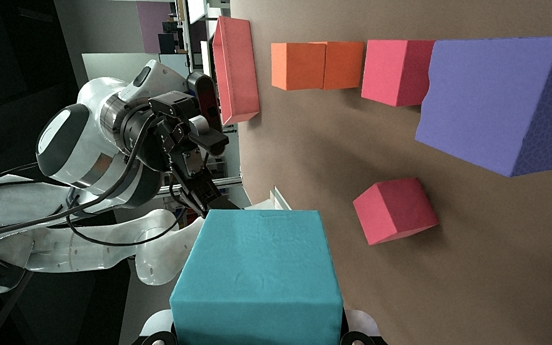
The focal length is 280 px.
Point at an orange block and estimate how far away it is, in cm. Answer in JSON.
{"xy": [299, 62], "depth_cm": 38.0}
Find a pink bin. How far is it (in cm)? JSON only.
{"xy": [225, 49], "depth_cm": 91.3}
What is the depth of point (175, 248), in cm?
71.9
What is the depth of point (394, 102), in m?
0.276
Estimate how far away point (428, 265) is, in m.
0.342
